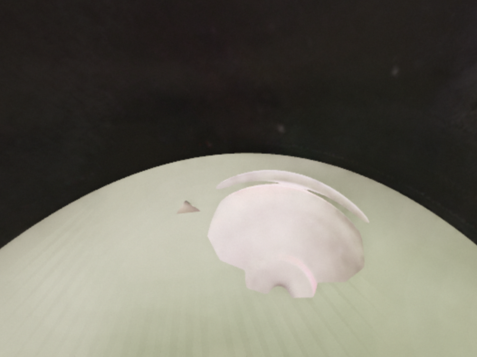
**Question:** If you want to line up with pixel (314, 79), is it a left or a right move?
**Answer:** right

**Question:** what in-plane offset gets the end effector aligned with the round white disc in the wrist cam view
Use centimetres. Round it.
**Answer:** left by 0 centimeters and up by 6 centimeters

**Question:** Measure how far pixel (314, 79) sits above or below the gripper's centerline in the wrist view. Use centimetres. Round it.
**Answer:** up by 12 centimeters

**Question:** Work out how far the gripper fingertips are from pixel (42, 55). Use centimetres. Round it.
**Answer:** 15 centimeters

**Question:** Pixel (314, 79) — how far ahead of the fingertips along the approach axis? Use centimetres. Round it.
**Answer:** 3 centimeters

